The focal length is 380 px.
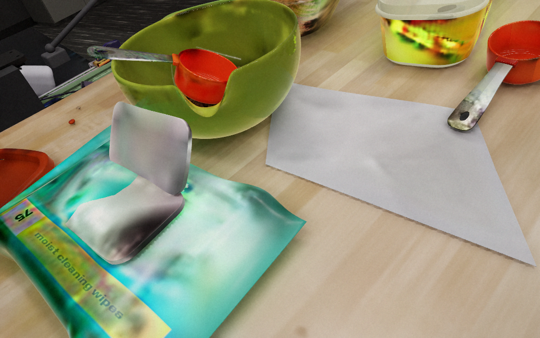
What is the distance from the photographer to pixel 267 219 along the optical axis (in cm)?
26.0

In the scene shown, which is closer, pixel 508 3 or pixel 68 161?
pixel 68 161

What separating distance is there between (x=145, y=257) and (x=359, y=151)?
19.6 cm

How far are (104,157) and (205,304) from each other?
0.172 meters

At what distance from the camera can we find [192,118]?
323mm

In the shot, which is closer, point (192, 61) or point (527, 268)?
point (527, 268)

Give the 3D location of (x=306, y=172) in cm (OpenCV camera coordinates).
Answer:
(3.1, 0.3, 32.7)

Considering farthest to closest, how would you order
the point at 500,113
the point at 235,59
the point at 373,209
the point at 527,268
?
the point at 235,59, the point at 500,113, the point at 373,209, the point at 527,268

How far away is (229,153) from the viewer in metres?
0.371

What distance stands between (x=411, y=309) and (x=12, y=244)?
0.275m

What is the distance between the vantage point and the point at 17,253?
0.878 feet

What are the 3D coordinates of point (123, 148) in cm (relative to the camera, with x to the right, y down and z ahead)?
(-11.8, -1.7, 30.6)

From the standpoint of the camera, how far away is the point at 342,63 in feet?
1.500

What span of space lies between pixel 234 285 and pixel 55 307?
0.109 meters

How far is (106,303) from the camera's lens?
0.221 metres

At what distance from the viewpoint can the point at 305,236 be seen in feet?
0.922

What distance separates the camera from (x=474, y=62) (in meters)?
0.406
